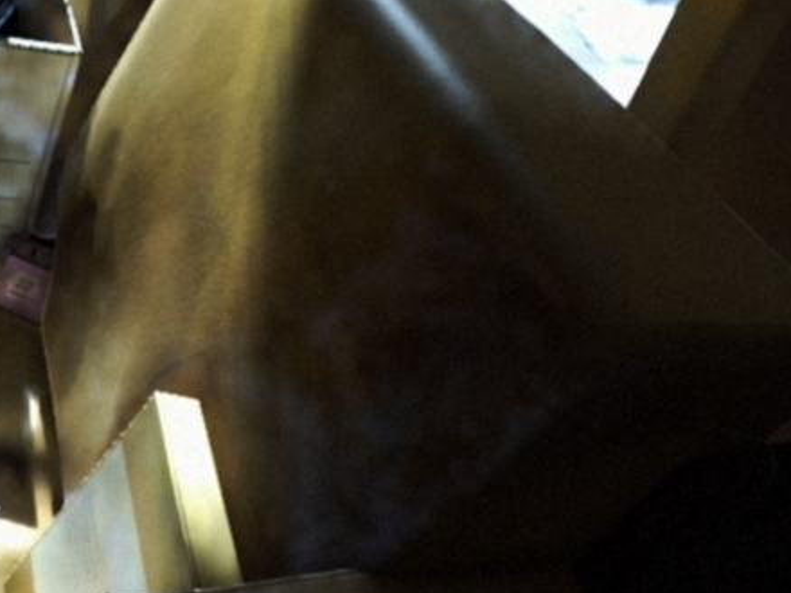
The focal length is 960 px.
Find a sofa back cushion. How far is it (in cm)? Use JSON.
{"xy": [567, 327], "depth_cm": 40.9}
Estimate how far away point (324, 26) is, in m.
0.591
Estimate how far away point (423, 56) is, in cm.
53.1
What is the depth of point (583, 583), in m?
0.489
